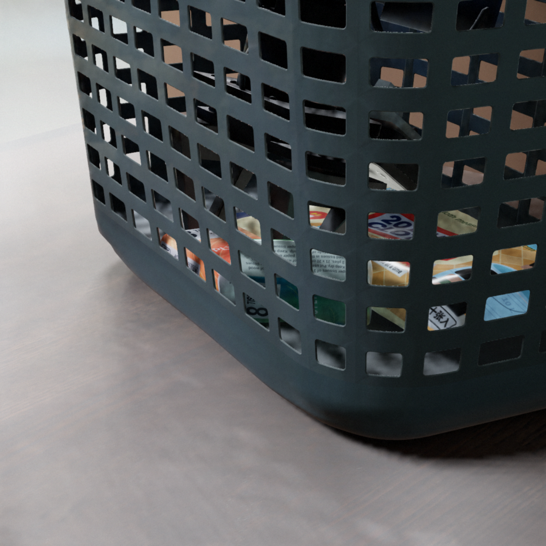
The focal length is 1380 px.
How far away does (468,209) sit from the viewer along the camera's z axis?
0.89 meters

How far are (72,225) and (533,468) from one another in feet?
1.41

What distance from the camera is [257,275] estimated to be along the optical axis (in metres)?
0.69

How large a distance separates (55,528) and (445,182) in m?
0.43

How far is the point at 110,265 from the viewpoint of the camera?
0.88 metres

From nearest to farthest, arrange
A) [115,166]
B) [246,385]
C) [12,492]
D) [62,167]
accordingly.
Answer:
[12,492], [246,385], [115,166], [62,167]

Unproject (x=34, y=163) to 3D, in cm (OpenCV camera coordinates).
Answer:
(-19.0, -8.7, 110.0)

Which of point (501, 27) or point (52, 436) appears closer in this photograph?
point (501, 27)

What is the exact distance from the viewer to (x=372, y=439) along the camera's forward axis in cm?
66.5

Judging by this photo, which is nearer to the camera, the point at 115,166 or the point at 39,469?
the point at 39,469

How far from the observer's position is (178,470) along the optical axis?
0.63m

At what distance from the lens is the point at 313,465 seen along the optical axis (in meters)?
0.64

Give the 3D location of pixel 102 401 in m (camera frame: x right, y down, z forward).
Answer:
(-0.086, 0.065, 0.699)

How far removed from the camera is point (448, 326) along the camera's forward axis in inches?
26.78

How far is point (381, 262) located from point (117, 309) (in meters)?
0.18

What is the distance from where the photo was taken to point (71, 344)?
2.511 ft

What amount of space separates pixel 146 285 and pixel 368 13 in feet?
1.06
